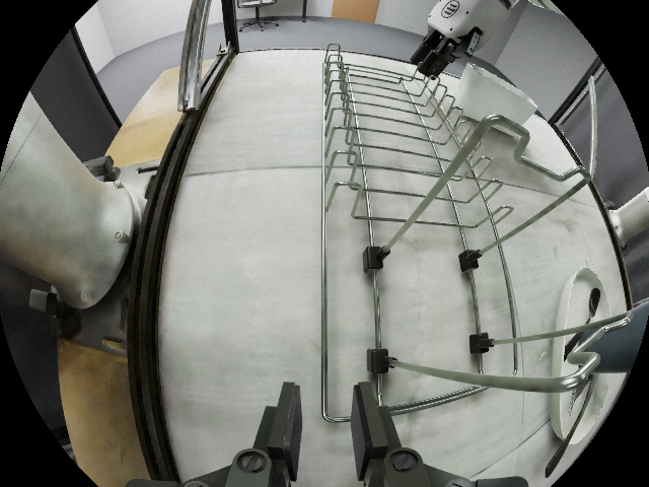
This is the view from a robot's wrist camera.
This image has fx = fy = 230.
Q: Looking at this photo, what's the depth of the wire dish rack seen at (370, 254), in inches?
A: 5.9in
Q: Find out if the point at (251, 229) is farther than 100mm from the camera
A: yes
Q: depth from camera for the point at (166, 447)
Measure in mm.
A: 90mm
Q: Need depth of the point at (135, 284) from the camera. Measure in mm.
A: 123mm
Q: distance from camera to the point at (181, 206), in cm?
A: 16.8cm
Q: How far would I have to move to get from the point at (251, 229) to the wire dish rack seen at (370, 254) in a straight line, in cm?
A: 8.8cm
